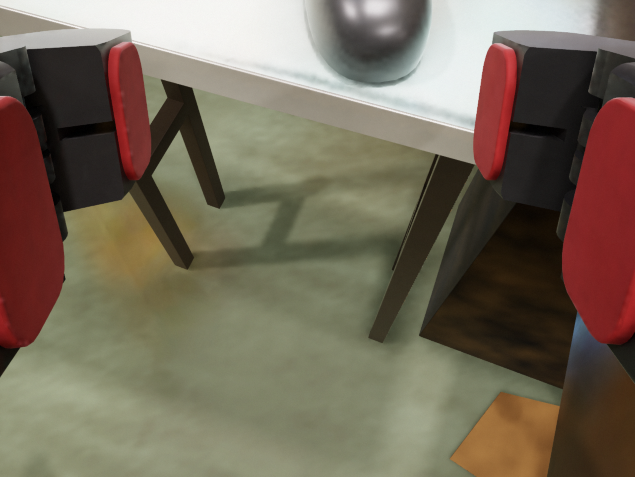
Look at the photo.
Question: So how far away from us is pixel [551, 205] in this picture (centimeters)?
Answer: 13.1

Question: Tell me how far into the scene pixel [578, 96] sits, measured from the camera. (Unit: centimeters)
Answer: 11.9

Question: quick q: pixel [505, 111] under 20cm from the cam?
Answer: Yes

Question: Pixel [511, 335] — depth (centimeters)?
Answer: 97.6

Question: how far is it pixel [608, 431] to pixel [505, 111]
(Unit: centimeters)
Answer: 29.4

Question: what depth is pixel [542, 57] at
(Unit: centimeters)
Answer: 12.0

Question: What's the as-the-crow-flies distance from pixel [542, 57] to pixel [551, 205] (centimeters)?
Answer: 3.6

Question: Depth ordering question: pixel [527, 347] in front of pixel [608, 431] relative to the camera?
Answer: No

